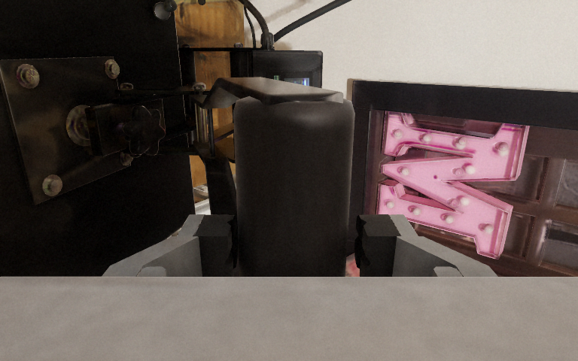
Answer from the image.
Depth-wise, along the approach, pixel (129, 128) lies in front of the fingers by 23 cm.
Depth aside, aligning with pixel (98, 58) needs a move of 20 cm to the left and 4 cm up.
The off-center distance of pixel (83, 138) from the gripper centerline is 21 cm to the left.
Lining my fingers up with pixel (129, 128) takes a sideways move of 15 cm to the left.
Only counting the approach direction, pixel (83, 138) is forward of the fingertip plane by 26 cm.
